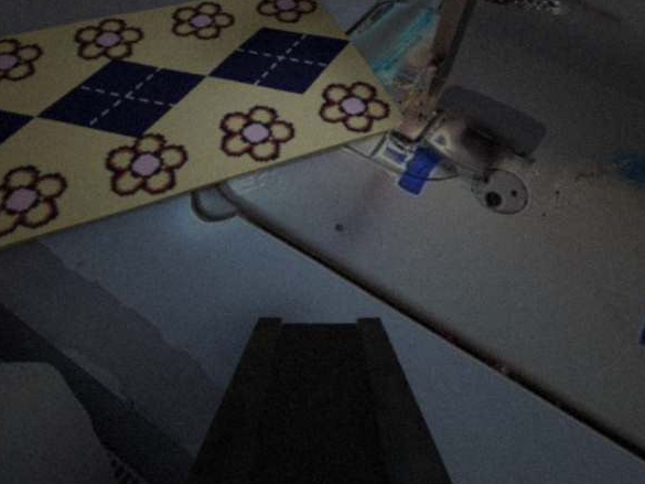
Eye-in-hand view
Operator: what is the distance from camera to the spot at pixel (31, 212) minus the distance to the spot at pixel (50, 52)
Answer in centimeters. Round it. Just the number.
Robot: -5
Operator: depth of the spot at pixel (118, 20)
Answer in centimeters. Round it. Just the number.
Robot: 23
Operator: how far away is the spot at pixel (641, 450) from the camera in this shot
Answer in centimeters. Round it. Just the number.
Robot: 14
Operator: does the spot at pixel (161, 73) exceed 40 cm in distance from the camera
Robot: No.
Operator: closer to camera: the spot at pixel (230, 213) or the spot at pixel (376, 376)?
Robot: spot at pixel (376, 376)
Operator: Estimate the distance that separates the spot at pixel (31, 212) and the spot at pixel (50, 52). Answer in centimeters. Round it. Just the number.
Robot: 10
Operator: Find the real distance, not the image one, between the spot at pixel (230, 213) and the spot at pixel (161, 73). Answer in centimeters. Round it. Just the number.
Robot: 9
